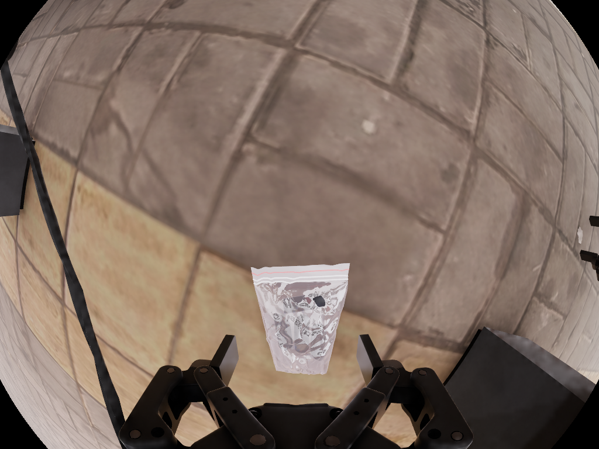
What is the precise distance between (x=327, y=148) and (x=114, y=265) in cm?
24.5

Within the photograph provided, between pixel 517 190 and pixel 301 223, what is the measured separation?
250 millimetres

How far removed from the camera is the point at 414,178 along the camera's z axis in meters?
0.181

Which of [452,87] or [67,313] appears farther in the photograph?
[67,313]

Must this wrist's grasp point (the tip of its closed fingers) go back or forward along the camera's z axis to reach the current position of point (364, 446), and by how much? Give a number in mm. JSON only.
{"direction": "back", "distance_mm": 102}

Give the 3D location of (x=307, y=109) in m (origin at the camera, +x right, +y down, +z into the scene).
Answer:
(0.007, -0.096, 0.177)

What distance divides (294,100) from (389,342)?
0.785 feet

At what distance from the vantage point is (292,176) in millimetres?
182

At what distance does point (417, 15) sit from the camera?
0.164 m

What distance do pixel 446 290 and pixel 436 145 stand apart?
139 mm

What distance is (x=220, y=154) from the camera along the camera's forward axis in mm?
181

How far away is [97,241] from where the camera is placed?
18.9cm

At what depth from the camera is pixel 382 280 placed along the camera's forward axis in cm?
18.9

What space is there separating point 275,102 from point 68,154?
27.6cm

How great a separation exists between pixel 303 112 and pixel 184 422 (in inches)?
15.94

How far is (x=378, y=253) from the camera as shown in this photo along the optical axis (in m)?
0.187

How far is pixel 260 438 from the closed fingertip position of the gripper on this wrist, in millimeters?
102

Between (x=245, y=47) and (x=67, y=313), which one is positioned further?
(x=67, y=313)

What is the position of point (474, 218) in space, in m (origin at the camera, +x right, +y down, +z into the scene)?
(0.171, -0.005, 0.183)

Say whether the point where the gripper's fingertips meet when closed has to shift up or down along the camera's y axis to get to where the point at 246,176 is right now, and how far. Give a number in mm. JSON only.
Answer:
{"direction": "up", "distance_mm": 125}

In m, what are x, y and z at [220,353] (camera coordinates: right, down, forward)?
(-0.048, 0.078, 0.119)

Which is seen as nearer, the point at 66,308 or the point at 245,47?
the point at 245,47

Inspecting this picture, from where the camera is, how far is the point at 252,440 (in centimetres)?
5.6

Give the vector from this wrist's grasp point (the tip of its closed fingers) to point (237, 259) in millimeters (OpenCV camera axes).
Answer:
(-51, -56, 30)

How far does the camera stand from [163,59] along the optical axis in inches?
6.78
